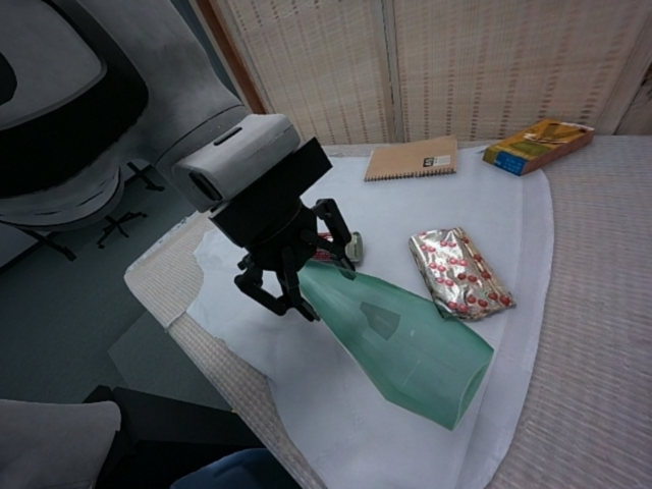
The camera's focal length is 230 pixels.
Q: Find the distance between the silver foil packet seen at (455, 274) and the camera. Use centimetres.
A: 33.1 centimetres, roughly.
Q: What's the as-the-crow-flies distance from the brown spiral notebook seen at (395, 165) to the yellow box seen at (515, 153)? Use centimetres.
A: It comes to 23.3 centimetres.
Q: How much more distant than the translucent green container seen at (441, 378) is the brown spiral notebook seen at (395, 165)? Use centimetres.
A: The brown spiral notebook seen at (395, 165) sits 41.3 centimetres further back.
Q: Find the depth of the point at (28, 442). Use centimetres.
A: I'd say 27.7 centimetres.
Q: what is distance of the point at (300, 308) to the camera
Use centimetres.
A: The point at (300, 308) sits about 25.6 centimetres away.
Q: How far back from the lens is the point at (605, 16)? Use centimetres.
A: Roughly 35.7 centimetres.
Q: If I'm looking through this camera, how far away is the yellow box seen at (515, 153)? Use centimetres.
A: Its depth is about 43.4 centimetres.
